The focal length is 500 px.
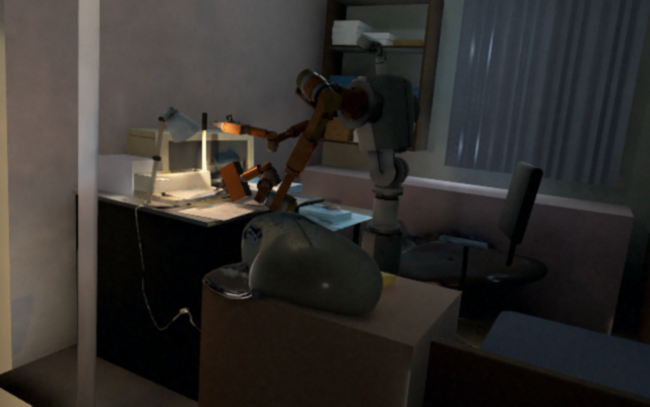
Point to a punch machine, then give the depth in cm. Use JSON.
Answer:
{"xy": [189, 177], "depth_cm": 226.3}

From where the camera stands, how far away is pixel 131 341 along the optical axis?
2.21 m

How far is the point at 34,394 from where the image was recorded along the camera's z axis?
201.7cm

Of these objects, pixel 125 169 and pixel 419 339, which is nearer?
pixel 419 339

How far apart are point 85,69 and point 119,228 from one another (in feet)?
2.46

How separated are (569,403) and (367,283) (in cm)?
51.7

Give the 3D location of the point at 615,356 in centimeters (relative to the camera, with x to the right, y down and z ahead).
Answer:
(98.9, 52.0, 169.3)

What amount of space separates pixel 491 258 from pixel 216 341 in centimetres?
195.6

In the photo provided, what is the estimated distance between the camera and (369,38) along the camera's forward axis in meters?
1.90

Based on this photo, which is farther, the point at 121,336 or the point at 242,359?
the point at 121,336

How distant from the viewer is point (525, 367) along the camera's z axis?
110.0cm

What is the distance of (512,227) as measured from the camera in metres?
2.68

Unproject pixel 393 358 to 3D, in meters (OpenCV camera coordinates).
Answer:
(0.168, 0.378, 1.217)

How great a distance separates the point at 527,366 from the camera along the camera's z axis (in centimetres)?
110.5

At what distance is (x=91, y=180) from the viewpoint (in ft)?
5.70

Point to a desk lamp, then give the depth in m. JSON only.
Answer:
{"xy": [178, 127], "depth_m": 1.985}

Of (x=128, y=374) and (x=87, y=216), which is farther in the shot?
(x=128, y=374)

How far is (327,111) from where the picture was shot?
1.57 meters

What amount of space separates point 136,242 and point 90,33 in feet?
2.84
